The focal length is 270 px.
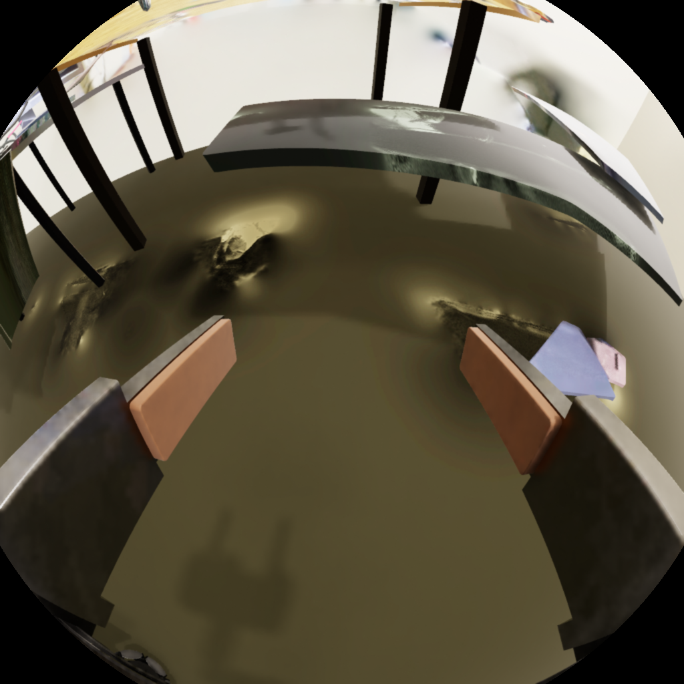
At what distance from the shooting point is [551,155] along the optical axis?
318 millimetres

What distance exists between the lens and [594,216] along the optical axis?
23.1 centimetres

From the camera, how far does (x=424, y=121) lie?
320 millimetres

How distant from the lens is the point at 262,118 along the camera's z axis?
306 mm

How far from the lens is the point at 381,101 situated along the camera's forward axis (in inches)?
14.04

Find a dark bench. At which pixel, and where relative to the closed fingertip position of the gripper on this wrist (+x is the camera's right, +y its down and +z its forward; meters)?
[603,202], offset (0.439, -0.237, 0.184)

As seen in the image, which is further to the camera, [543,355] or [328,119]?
[543,355]

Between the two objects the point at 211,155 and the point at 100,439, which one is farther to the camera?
the point at 211,155

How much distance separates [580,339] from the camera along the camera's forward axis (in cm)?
42.2

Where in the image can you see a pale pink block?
(598, 346)

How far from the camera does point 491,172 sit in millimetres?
252

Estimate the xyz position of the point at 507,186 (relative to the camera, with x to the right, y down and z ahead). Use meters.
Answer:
(0.206, -0.193, 0.258)

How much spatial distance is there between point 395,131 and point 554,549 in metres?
0.423

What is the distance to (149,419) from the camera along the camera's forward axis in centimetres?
4.2

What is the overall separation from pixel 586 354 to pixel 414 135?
20.63 inches

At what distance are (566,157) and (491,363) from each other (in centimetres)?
63.7

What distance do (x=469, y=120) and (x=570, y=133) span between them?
1.081ft

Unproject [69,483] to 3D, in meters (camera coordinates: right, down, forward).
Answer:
(-0.041, 0.021, 0.022)

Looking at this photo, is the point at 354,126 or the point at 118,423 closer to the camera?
the point at 118,423
